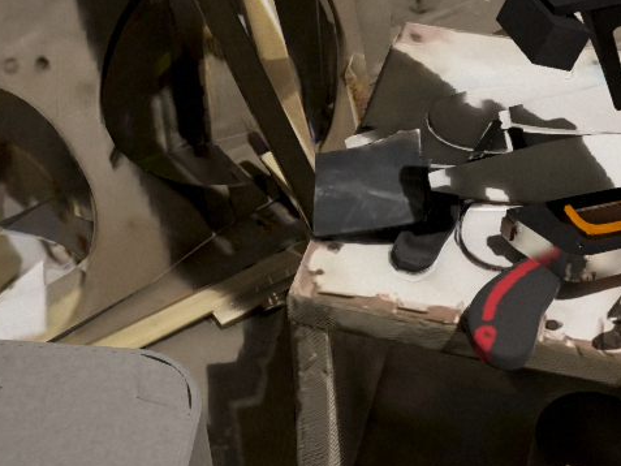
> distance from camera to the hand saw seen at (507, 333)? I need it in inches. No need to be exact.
approximately 22 inches
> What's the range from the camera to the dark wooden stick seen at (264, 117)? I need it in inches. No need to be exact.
approximately 36 inches
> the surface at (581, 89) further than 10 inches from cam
yes
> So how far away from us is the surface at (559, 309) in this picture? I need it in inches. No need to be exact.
approximately 24 inches
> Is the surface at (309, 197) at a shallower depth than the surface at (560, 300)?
no
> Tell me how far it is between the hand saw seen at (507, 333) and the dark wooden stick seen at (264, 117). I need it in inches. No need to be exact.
approximately 16 inches
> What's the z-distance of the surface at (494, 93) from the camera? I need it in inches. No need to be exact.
approximately 30 inches
